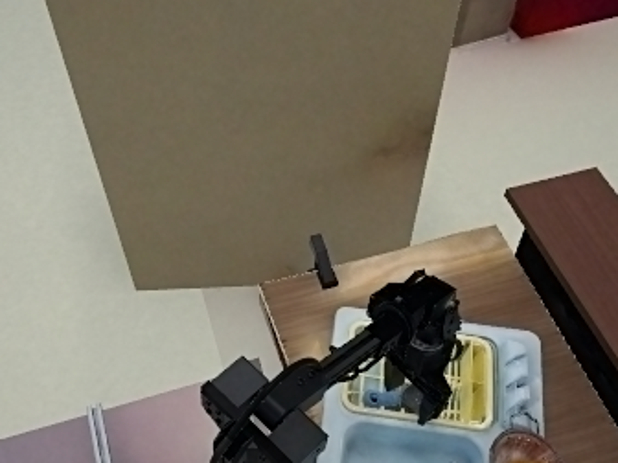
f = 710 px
1. Please give distance of the metal colander located at [530, 451] from pixel [387, 406]. Answer in cm.
18.5 cm.
2. Report the depth value at the metal colander located at [530, 451]. Answer in cm.
84.4 cm.
3. Please estimate how far pixel [366, 447] lies from pixel [352, 410]. Answer in cm.
7.0 cm.
4. What is the distance between the camera and pixel [525, 417] (cm)?
86.1 cm.
5. Work out how far pixel [352, 410] is from the camera's viewpoint. Answer in cm.
87.0 cm.
